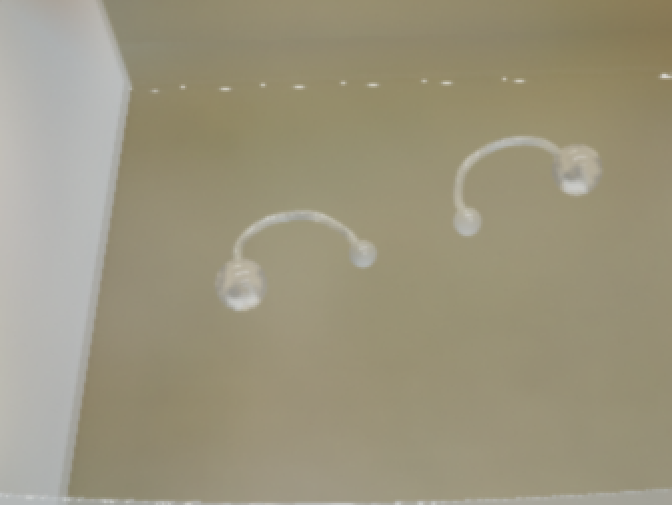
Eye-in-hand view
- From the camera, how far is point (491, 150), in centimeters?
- 15.3 cm
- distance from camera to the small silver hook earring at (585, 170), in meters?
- 0.146 m
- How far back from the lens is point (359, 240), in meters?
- 0.146 m
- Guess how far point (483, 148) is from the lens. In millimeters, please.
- 153 mm
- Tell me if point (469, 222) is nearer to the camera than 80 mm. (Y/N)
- N
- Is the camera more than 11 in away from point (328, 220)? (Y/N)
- N
